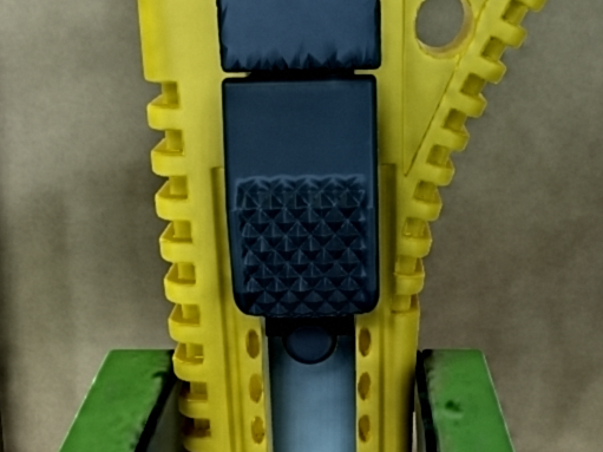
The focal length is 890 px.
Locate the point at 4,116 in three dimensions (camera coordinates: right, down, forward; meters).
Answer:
(-0.050, -0.018, 0.155)

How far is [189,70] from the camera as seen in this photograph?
0.264 feet

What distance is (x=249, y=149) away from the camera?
80 millimetres

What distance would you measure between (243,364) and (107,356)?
0.055ft

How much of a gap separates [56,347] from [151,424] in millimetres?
91

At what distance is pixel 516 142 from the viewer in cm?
15.1

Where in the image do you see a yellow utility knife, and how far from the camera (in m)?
(270, 71), 0.080 m

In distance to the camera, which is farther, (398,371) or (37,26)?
(37,26)

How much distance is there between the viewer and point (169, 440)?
8.9 centimetres

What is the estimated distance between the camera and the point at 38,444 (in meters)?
0.17

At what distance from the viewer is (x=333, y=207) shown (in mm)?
80

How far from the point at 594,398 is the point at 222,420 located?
0.10 metres

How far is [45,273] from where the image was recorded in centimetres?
16.3

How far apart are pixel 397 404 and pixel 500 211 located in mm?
73

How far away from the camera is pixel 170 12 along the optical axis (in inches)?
3.11

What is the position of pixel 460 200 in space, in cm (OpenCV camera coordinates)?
(2.8, -0.4, 15.5)
